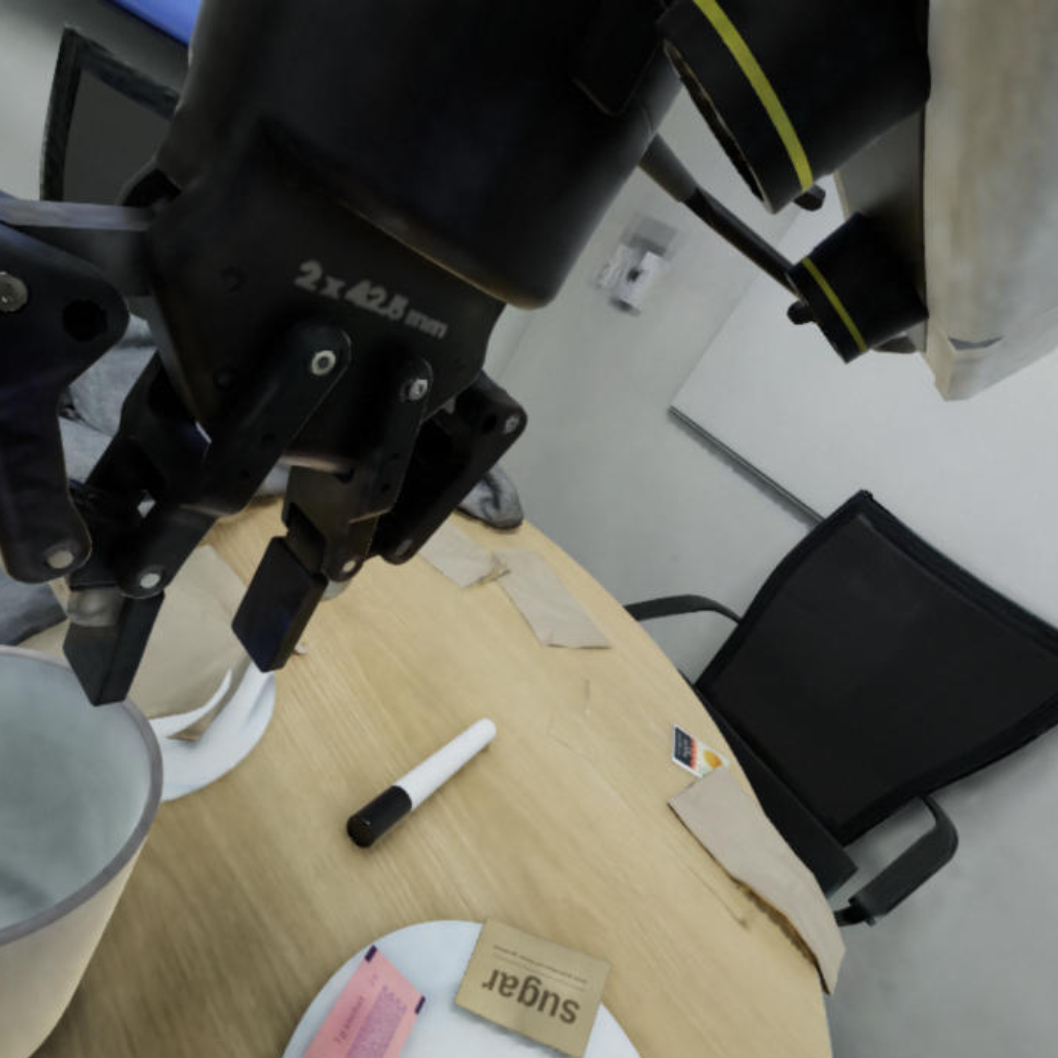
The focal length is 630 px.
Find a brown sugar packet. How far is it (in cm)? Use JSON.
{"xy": [513, 988], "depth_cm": 30.0}
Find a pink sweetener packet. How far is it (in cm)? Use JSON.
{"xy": [369, 1000], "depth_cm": 26.3}
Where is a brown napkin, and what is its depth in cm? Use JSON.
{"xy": [519, 577], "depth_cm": 68.0}
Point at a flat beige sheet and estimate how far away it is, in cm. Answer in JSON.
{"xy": [712, 815], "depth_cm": 50.5}
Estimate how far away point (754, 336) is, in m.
1.432
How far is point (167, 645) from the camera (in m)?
0.358
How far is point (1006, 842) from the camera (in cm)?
101.3
